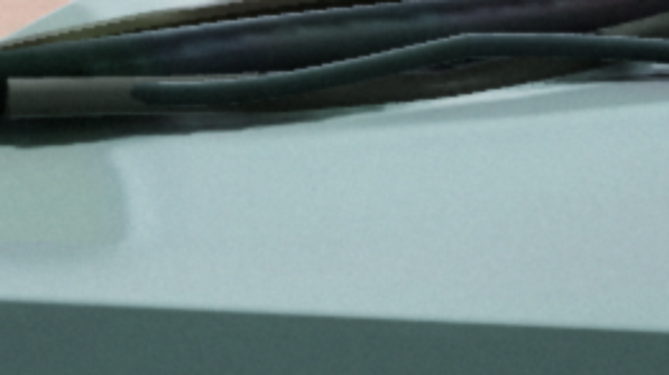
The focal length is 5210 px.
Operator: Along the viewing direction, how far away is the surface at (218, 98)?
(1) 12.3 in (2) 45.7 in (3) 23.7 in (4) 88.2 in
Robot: (2)
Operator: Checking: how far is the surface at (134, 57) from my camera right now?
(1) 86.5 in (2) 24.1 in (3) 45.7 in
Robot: (3)
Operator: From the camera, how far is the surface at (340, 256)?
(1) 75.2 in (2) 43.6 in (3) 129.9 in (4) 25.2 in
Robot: (2)
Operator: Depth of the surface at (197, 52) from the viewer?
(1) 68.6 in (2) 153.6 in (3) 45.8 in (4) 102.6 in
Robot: (3)
